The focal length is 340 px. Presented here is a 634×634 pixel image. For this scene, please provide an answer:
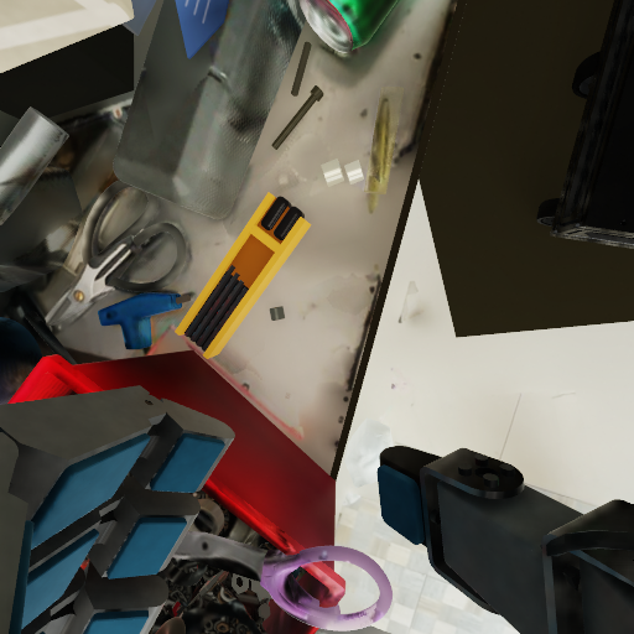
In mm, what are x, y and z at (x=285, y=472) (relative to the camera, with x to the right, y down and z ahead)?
(-24, 119, 262)

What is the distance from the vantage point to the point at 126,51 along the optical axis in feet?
0.992

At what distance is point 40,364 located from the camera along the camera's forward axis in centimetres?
18.9

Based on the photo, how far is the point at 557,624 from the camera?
0.072m

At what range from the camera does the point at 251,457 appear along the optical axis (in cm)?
24.7

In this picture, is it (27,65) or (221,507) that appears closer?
(221,507)

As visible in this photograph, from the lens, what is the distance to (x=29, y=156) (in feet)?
0.753

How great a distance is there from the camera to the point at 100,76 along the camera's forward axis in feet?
0.950

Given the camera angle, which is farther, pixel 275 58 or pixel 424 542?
pixel 275 58

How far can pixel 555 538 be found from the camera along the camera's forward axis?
0.070 meters

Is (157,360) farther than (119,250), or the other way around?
(119,250)

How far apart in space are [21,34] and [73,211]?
17.6cm

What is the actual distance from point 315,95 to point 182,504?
11.58 inches

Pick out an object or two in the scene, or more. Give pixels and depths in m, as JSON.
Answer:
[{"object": "purple handled scissors", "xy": [269, 562], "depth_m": 0.196}, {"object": "grey case", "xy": [211, 95], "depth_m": 0.236}, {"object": "long silver-grey bar", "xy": [43, 139], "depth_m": 0.229}, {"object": "grey handled scissors", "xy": [89, 282], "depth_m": 0.331}]

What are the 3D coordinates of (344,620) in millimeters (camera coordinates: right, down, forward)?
(15, 166, 186)

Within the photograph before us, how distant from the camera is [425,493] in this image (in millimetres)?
109

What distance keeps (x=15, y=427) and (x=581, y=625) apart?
131 millimetres

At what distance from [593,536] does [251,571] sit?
0.665 feet
